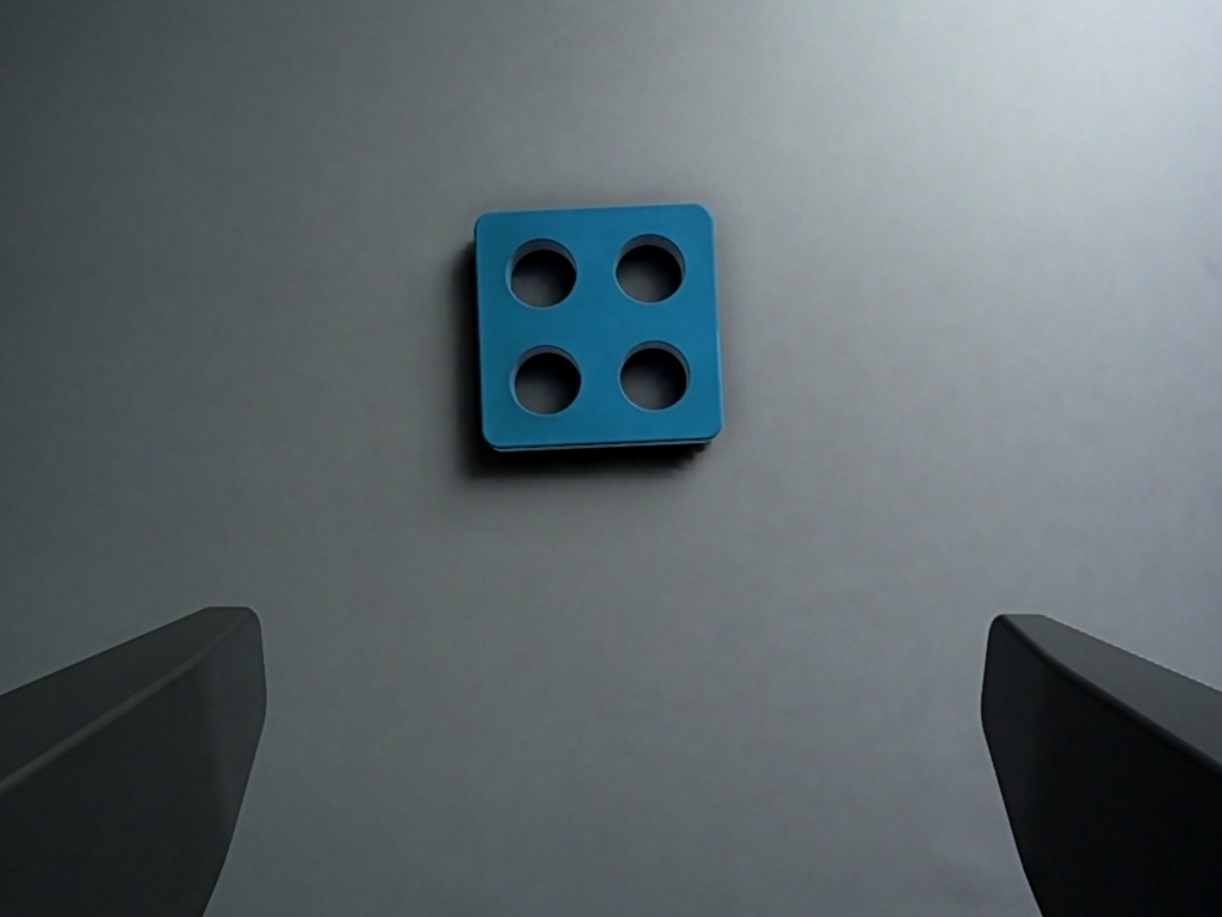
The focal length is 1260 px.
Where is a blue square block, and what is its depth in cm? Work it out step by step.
Location: (598, 339)
Edge pixels: (477, 332), (718, 322)
Span in the image = √((718 − 477)² + (332 − 322)²) = 241 px
Real span ≈ 4.4 cm
Depth = focal length × real span ÷ span in the image = 1260 × 4.4 ÷ 241 = 23.0 cm
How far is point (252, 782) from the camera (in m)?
0.238
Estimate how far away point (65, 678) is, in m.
0.086
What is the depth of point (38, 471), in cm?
24.1
